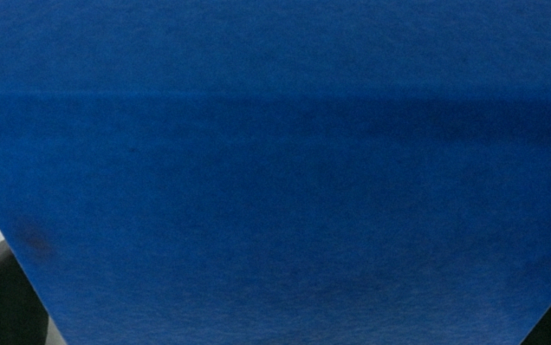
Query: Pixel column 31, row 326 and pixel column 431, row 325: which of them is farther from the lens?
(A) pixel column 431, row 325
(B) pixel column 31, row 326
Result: B
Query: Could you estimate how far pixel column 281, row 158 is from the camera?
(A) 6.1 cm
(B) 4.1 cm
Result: B
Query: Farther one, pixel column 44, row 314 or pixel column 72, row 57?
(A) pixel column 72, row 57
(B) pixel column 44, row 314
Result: B
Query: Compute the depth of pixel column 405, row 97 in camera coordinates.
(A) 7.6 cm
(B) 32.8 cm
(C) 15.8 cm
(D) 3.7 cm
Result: D
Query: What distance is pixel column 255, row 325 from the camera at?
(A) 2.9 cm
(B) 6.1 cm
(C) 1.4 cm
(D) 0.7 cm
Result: B
